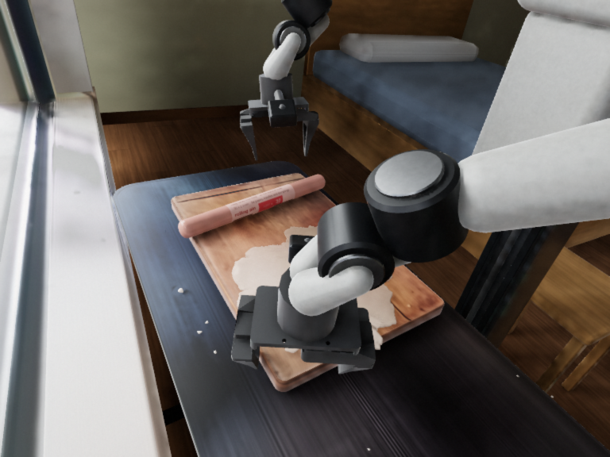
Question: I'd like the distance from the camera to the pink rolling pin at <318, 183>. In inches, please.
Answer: 28.5 inches

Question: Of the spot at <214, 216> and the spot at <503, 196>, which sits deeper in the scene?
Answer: the spot at <214, 216>

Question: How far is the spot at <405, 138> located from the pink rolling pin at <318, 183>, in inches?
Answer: 60.8 inches

